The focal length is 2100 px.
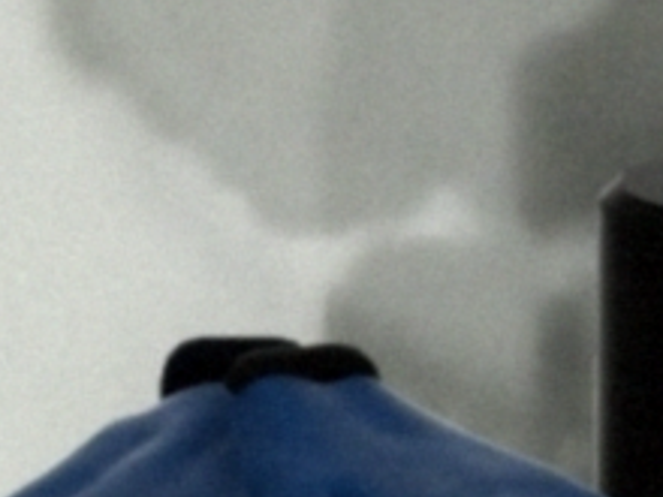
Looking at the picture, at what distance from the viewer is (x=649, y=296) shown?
13.7 cm

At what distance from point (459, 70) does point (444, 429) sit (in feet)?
0.165

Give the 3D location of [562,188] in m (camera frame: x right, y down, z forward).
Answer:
(0.019, -0.005, 0.173)

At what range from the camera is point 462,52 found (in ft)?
0.556

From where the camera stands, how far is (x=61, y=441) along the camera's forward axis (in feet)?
0.601

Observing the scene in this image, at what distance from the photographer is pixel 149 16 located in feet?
0.556

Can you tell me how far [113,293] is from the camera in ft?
0.584

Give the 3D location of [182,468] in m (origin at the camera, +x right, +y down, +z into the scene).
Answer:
(-0.009, 0.013, 0.124)

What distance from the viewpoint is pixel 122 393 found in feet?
0.595

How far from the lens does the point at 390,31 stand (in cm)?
16.9

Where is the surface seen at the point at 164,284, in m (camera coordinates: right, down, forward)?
(-0.014, 0.003, 0.178)

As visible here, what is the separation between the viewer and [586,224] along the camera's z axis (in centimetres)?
17.5

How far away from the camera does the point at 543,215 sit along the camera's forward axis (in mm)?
174
